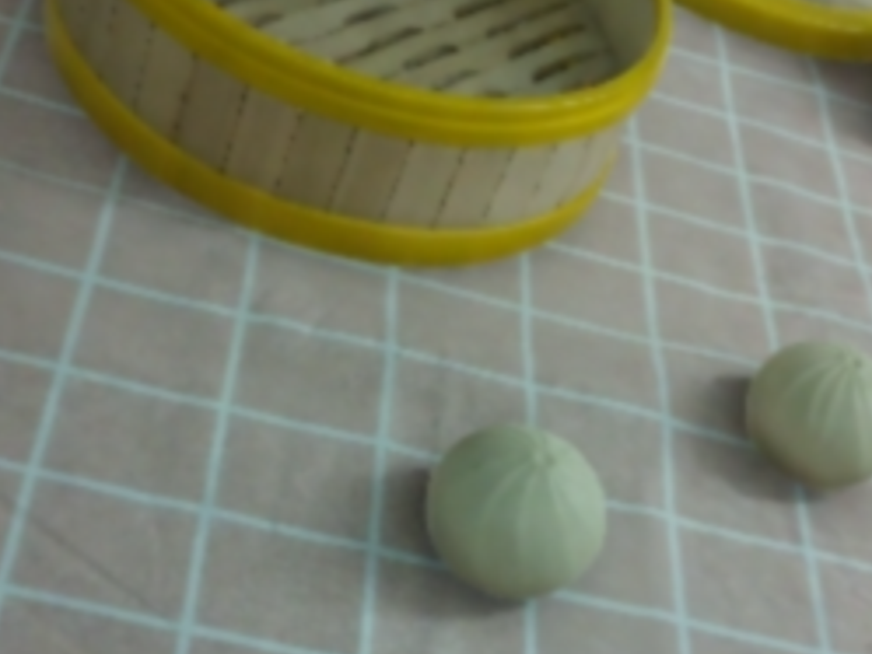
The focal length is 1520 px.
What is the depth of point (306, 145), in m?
0.477
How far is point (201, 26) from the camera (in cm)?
46.3
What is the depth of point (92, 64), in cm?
50.5
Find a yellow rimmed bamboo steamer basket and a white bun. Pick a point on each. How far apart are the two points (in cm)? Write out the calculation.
Yellow rimmed bamboo steamer basket: pixel (138, 15), depth ≈ 47.7 cm
White bun: pixel (824, 414), depth ≈ 48.1 cm
Offset in the image plane ≈ 25.0 cm
Depth offset = 48.1 − 47.7 = 0.4 cm
Distance = √(offset in the image plane² + depth offset²) = √(25.0² + 0.4²) = 25.0 cm
